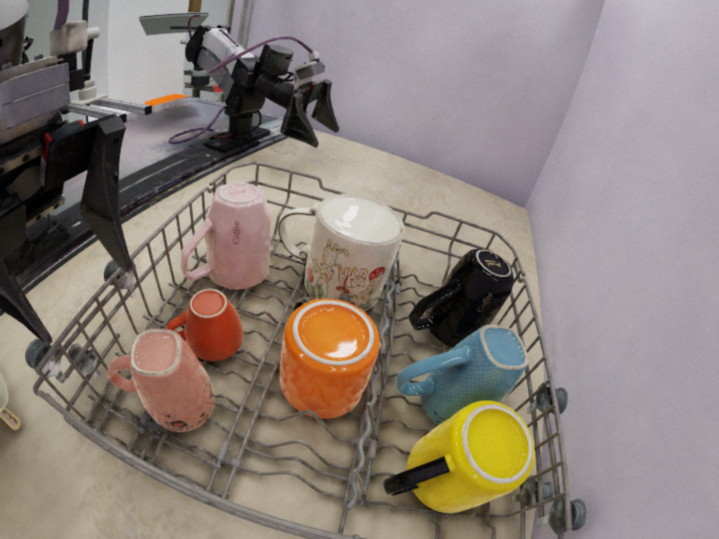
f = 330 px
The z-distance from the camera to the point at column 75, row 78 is 10.6 centimeters.
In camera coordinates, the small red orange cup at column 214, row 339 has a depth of 29.2 centimeters.
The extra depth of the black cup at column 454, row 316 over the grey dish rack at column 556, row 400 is 11.8 centimeters.
